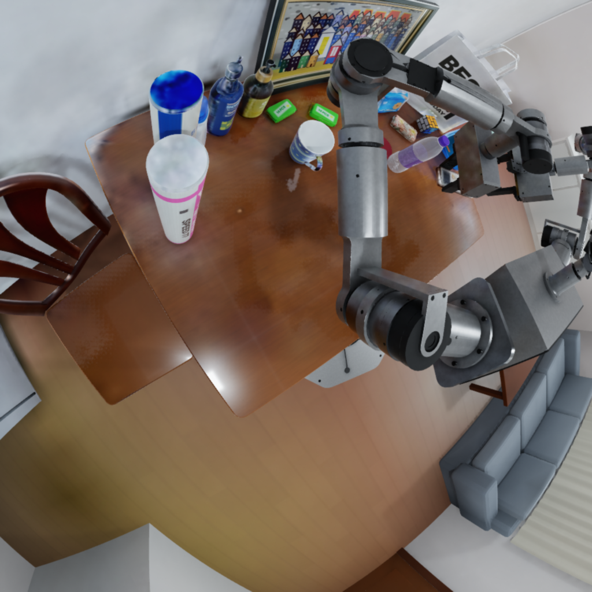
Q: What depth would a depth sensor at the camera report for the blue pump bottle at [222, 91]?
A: 484 millimeters.
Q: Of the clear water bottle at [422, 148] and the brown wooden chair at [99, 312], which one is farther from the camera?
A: The brown wooden chair.
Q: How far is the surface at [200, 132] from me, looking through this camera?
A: 483 millimeters.
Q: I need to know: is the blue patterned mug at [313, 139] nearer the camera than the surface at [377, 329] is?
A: No.
